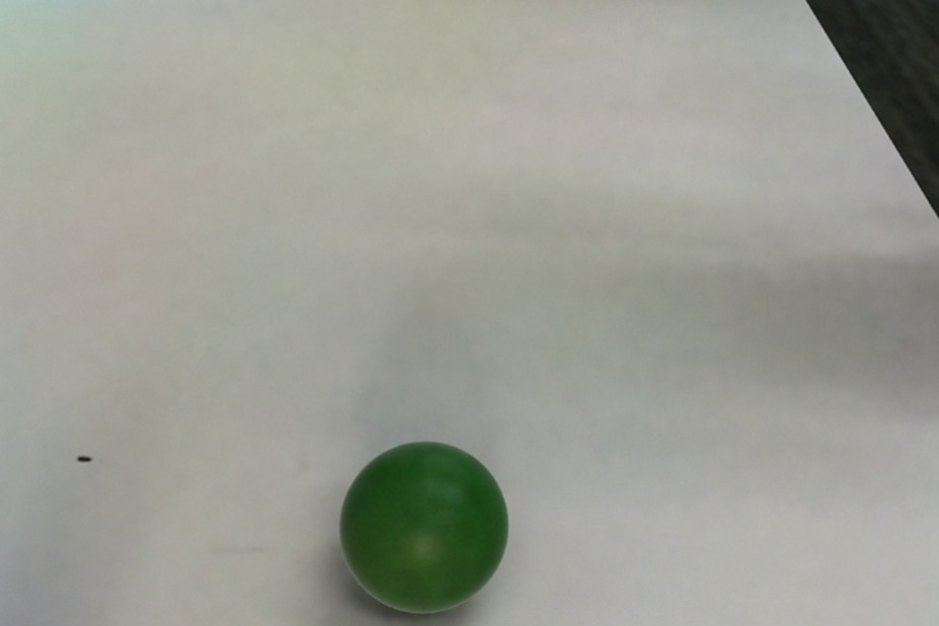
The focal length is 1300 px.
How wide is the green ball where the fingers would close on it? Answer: 4.3 centimetres.
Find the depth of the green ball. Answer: 32.0 centimetres.
